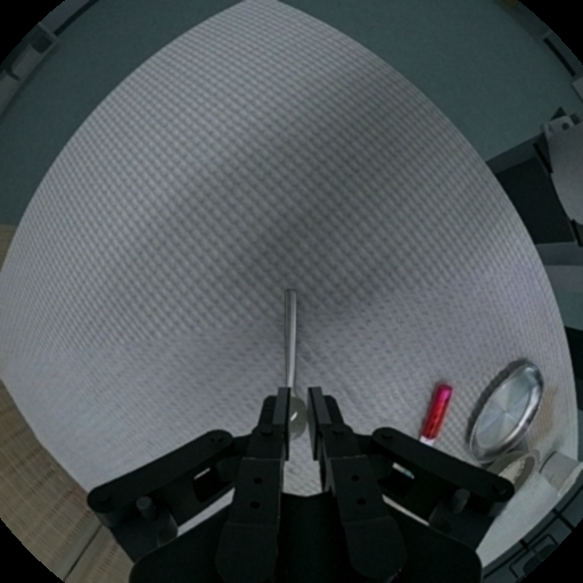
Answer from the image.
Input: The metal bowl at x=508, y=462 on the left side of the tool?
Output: no
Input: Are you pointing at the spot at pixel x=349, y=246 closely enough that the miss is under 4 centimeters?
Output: no
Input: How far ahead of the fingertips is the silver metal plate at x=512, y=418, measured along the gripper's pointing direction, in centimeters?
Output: 7.7 centimeters
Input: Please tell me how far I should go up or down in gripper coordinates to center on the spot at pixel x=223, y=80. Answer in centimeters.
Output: 25.8 centimeters up
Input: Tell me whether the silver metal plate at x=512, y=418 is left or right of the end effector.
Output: right
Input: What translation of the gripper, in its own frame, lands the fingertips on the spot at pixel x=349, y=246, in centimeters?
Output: 4.1 centimeters right, 8.9 centimeters up, 8.2 centimeters forward
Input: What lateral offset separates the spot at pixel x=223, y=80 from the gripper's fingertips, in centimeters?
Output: 7.0 centimeters left
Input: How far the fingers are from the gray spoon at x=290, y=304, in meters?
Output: 0.089 meters
